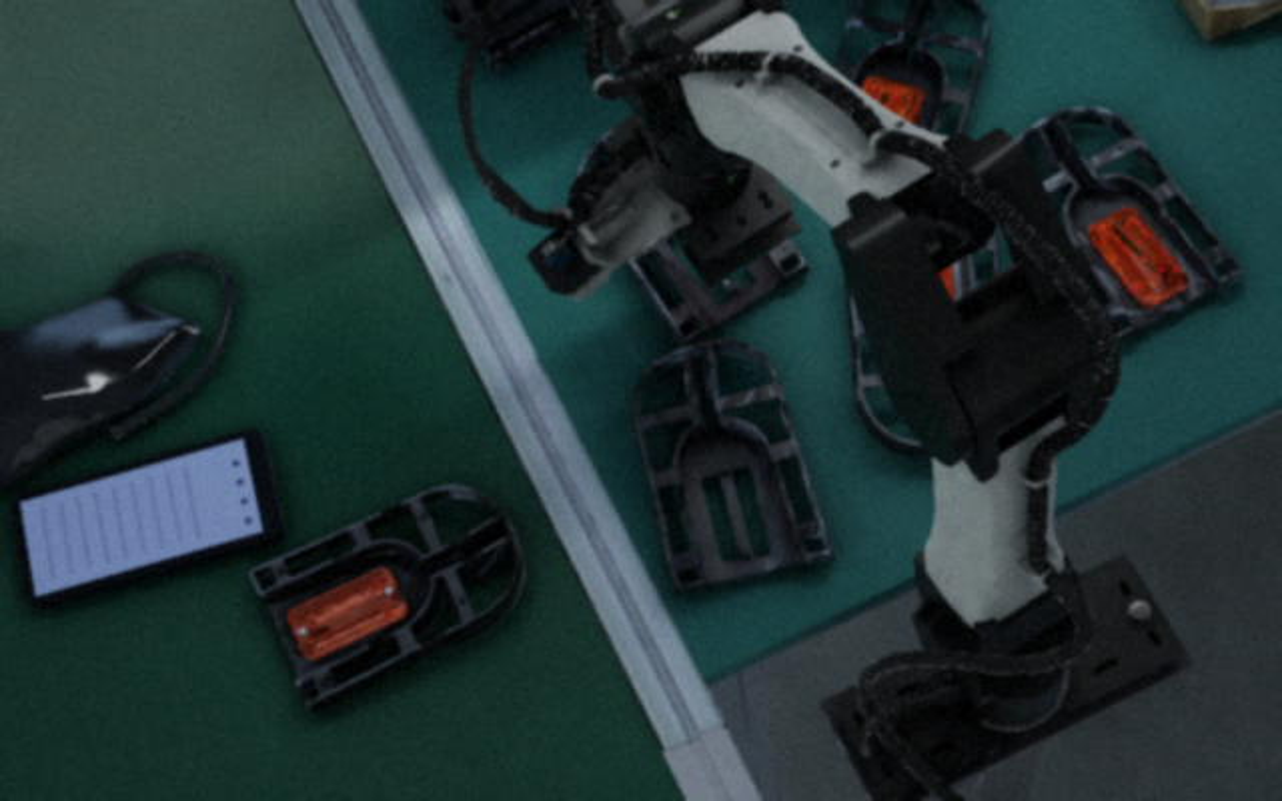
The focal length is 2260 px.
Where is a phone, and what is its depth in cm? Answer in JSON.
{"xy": [187, 523], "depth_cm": 145.3}
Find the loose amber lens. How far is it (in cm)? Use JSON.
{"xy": [1156, 269], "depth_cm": 146.4}
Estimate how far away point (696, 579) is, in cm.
141.2
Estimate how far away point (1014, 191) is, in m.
0.988
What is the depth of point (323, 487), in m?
1.469
